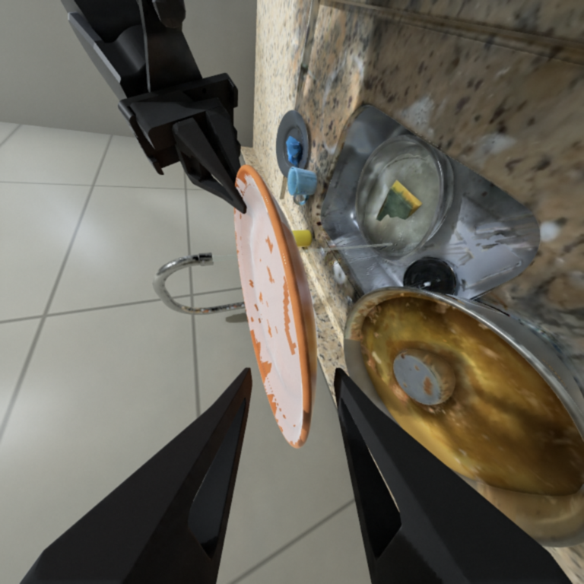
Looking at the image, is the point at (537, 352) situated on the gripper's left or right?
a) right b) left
a)
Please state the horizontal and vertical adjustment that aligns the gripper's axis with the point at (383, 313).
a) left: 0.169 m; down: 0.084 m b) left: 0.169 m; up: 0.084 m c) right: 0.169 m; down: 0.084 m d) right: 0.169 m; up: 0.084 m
c)
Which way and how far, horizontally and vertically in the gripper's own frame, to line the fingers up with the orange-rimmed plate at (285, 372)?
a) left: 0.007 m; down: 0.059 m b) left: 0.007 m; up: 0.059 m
a)
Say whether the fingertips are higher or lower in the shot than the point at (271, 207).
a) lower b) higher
a)
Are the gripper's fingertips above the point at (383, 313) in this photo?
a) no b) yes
a)
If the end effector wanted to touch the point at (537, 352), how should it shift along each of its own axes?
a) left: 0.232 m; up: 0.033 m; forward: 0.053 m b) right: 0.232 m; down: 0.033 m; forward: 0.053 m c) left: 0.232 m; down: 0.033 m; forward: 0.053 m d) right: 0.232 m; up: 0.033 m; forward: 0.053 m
b)
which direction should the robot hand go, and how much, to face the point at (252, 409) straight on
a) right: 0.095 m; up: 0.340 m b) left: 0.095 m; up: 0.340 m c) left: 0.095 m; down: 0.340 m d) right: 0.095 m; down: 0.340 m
c)
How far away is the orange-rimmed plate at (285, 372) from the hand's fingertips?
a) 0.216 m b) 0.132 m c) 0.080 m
c)
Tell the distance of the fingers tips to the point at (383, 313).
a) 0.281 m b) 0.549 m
a)
